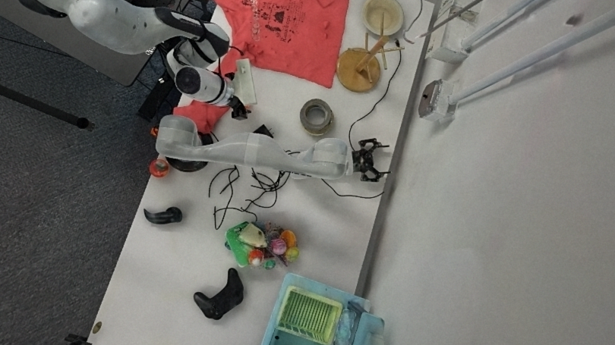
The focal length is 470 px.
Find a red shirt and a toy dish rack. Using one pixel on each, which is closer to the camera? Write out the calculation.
Red shirt: pixel (288, 14), depth ≈ 168.0 cm
Toy dish rack: pixel (335, 305), depth ≈ 144.2 cm
Compare the depths: 144.2 < 168.0
Answer: toy dish rack
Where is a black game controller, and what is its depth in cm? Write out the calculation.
Position in the image: (220, 307)
Edges: (201, 310), (241, 282)
Size in pixels = sqrt((241 - 201)^2 + (310 - 282)^2) = 49 px
Physical size ≈ 14.6 cm
Distance from the camera = focal length * physical size / size in pixels = 470 * 14.6 / 49 = 140.0 cm
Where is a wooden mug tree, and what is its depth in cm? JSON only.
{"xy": [364, 62], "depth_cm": 156.8}
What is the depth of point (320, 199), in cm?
159.5
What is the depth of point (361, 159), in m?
1.59
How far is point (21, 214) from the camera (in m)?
2.10
